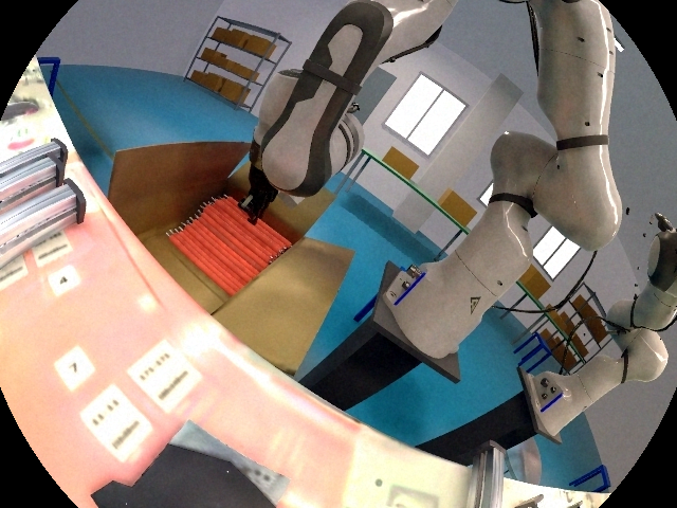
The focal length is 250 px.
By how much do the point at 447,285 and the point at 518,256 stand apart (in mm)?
115

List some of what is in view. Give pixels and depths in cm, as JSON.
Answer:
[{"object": "red tube", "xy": [233, 241], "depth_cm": 56.8}, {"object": "red roller", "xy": [231, 212], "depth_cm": 59.7}, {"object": "flat rectangular slab", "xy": [220, 451], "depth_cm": 12.3}, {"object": "silver metal bar", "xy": [490, 453], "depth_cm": 21.3}]

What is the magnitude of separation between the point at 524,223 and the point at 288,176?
0.341 meters

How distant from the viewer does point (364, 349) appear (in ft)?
1.515

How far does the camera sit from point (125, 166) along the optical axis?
281 millimetres

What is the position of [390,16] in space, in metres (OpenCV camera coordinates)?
(0.050, -0.226, 0.159)

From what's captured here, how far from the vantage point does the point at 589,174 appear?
7.12 inches

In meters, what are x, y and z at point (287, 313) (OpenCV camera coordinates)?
(-0.082, 0.095, 0.386)

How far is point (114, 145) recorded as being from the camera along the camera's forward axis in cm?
129.8

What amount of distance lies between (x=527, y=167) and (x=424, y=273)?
9.11 inches

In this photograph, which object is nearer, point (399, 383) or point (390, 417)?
point (390, 417)

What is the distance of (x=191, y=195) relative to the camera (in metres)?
0.533

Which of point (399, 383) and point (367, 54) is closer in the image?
point (367, 54)

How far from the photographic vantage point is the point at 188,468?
98mm

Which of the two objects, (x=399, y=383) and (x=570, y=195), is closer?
(x=570, y=195)

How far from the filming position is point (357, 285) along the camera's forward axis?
6.075 ft

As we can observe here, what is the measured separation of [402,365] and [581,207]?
41.2 cm

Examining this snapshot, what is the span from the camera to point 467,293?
0.326 metres
